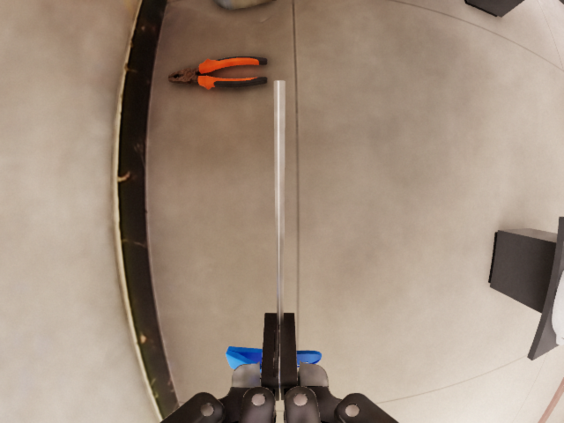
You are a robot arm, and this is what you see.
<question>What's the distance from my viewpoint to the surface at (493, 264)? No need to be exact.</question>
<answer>~15 in</answer>
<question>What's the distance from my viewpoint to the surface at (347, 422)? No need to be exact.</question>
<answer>~3 in</answer>
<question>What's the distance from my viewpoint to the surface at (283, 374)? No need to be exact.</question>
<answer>~3 in</answer>
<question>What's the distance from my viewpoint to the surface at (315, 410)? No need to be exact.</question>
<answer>~3 in</answer>
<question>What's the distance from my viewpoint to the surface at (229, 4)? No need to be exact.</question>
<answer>~13 in</answer>
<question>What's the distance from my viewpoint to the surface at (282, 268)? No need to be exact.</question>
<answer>~4 in</answer>
